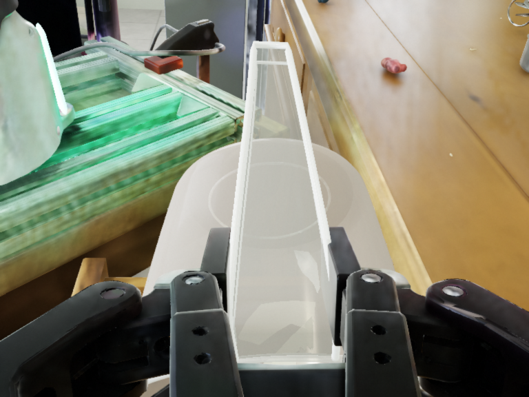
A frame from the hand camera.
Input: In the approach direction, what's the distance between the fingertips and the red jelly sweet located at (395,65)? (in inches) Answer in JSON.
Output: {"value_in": 11.7}
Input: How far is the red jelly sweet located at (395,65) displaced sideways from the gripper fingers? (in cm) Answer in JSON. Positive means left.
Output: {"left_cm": -10.6}
